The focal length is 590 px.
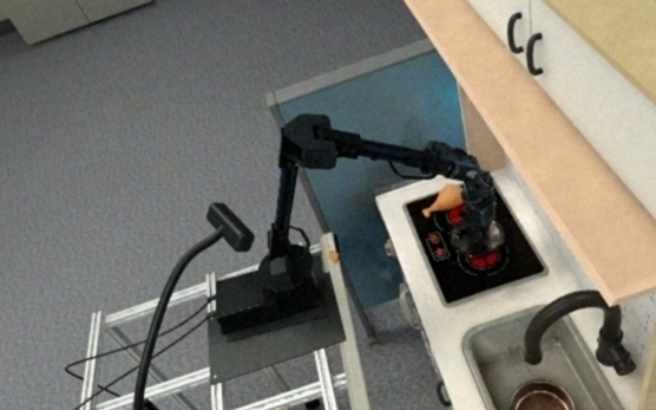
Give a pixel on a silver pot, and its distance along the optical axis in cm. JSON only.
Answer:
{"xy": [546, 399], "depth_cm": 93.0}

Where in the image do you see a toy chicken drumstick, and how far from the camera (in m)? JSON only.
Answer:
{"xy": [450, 199], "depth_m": 1.149}

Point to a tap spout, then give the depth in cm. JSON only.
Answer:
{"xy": [563, 303], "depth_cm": 76.0}

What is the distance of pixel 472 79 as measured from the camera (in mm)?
741

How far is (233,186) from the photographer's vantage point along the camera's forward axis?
246.4 cm

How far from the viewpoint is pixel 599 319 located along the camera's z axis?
0.93 m

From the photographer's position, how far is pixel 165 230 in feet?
7.82

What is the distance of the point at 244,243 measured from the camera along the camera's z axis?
74.3 cm

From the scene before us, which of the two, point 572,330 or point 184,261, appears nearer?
point 184,261

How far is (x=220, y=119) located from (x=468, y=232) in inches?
79.21

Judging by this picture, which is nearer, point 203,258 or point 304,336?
point 304,336

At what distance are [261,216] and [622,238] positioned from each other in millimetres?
1840

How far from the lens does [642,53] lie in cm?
48.6

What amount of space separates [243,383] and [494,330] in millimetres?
1031

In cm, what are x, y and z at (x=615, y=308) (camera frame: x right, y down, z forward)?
(38.6, 14.0, 77.8)

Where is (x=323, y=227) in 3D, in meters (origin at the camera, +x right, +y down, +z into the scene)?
(-0.010, 0.054, 1.411)

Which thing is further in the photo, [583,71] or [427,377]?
[427,377]

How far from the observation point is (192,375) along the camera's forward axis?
3.617ft

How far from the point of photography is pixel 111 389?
6.288 feet

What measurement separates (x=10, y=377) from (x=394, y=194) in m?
1.62
